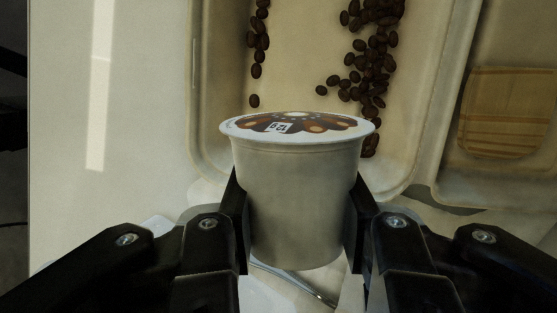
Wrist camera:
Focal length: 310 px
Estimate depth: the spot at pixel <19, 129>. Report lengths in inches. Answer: Depth: 22.8 in.
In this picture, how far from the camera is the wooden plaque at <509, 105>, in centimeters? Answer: About 22.1 cm.
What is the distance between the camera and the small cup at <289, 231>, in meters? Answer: Around 0.093 m.
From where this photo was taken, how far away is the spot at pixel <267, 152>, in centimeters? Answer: Around 8.5 cm.
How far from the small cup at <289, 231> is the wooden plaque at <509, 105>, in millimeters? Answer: It comes to 214 mm.
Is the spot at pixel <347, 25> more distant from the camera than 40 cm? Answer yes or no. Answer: No.
